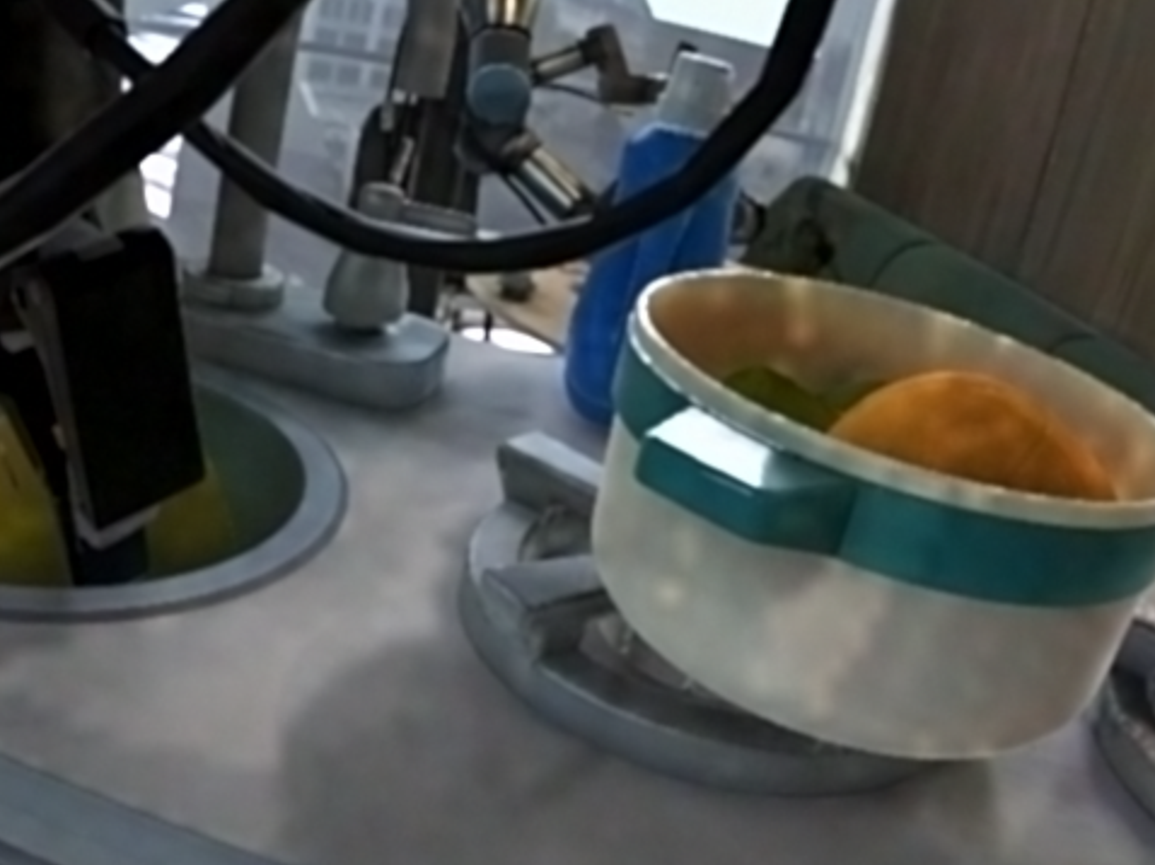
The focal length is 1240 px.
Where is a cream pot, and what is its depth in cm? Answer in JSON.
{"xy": [793, 595], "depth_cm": 21.2}
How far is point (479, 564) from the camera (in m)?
0.293
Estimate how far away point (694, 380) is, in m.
0.218
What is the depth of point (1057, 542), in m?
0.198
